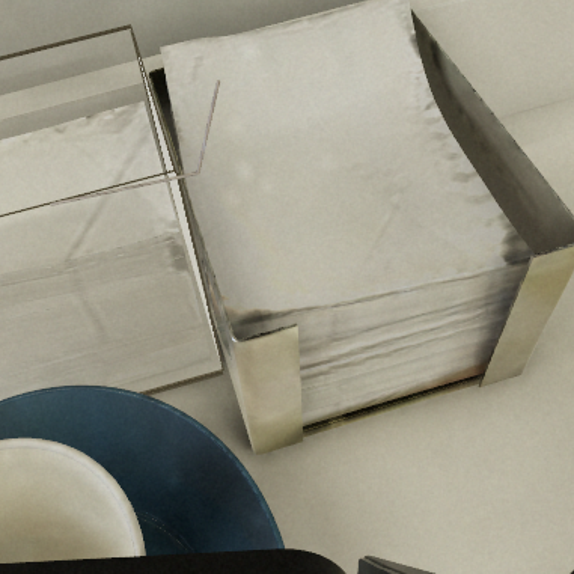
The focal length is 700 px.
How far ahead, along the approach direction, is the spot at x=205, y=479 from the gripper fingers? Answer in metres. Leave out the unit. 0.114
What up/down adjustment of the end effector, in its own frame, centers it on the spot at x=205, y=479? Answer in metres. 0.075 down
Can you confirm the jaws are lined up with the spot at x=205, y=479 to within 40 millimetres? no
